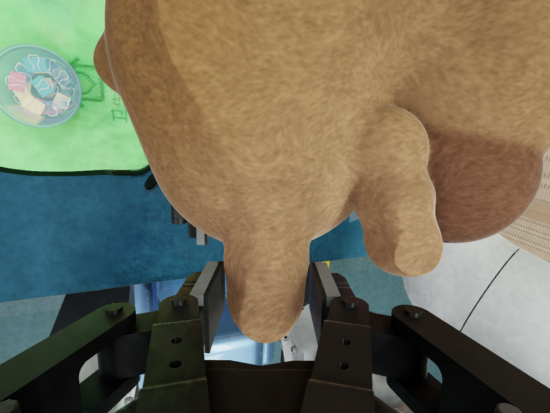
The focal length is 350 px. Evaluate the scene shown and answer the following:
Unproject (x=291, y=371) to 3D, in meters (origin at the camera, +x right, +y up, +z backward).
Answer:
(0.004, -0.038, -0.081)

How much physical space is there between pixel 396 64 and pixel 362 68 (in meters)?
0.016

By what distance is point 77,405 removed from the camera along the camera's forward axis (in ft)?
0.288

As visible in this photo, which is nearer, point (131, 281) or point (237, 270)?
point (237, 270)

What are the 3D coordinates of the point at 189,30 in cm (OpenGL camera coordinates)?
(-2.7, 5.6, -11.0)

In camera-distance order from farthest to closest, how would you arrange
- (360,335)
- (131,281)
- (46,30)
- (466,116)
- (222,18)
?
1. (131,281)
2. (46,30)
3. (466,116)
4. (222,18)
5. (360,335)

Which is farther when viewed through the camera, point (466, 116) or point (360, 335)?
point (466, 116)

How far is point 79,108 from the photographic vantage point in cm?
56.5

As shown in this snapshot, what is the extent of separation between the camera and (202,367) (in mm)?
73

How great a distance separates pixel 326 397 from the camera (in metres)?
0.061

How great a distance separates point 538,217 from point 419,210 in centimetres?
152.3

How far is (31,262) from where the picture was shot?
0.610 metres

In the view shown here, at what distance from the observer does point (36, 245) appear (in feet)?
1.983

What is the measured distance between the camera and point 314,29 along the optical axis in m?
0.111

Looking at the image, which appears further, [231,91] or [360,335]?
[231,91]

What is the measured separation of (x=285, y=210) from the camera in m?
0.130

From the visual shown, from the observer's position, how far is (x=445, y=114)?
137 mm

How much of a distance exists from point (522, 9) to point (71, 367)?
0.168 metres

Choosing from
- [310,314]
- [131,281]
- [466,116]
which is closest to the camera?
[466,116]

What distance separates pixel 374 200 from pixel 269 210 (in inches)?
1.60

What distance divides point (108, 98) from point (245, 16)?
21.62 inches

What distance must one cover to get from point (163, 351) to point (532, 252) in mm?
1652

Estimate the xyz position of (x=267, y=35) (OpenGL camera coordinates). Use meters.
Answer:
(-0.002, 0.054, -0.111)
